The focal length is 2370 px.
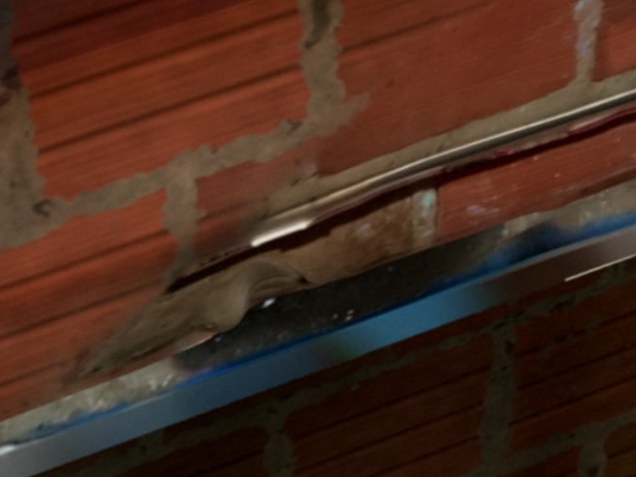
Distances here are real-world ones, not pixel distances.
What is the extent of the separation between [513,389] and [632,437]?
186mm

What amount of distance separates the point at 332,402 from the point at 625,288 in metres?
0.261

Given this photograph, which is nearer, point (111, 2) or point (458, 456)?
point (111, 2)

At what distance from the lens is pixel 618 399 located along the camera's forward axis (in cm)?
204.8

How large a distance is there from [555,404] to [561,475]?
0.112m

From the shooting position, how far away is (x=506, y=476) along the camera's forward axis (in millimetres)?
2061

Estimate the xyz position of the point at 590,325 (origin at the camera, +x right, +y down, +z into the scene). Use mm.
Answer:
(223, 71, 1948)

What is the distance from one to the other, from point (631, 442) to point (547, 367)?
18.4 centimetres

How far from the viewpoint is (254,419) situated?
1.843 m

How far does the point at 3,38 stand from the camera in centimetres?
132.3

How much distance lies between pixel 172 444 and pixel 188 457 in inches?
1.07

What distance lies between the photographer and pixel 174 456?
6.016ft

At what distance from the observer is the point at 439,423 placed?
77.02 inches

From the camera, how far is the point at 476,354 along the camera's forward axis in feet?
6.258

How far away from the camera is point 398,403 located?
75.21 inches

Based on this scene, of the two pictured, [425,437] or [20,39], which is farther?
[425,437]

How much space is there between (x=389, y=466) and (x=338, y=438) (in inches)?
3.14

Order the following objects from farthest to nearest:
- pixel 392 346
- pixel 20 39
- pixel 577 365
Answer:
pixel 577 365 → pixel 392 346 → pixel 20 39

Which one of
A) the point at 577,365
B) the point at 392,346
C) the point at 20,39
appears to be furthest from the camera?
the point at 577,365

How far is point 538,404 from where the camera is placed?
1.999 metres

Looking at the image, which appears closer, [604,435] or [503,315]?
[503,315]

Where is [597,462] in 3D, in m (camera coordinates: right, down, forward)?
(0.248, 0.198, 2.109)

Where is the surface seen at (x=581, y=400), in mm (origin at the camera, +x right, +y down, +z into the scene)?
(224, 138, 2024)
